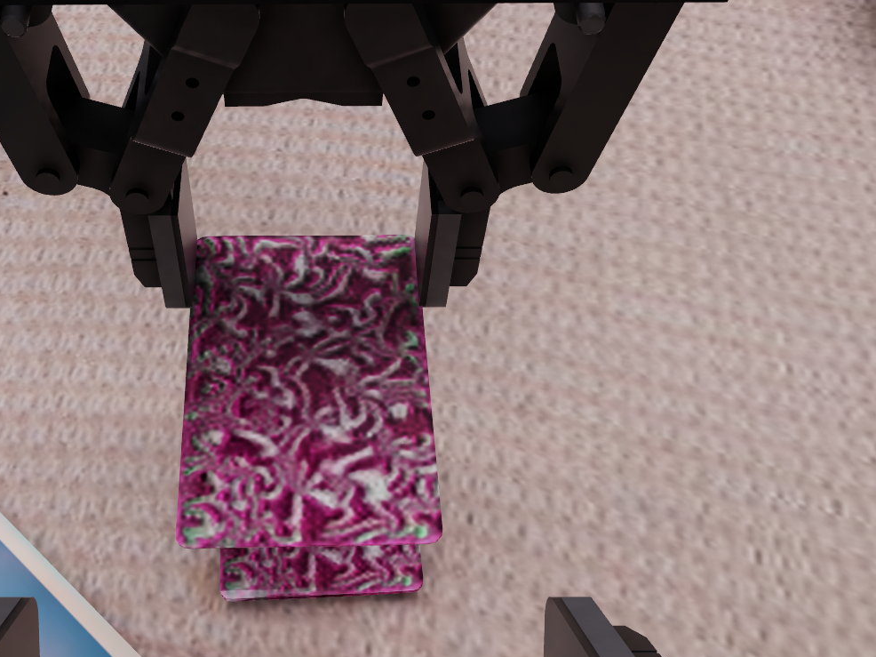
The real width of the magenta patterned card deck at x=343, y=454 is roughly 5.7 cm.
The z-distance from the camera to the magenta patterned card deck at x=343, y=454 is 24.6 cm.
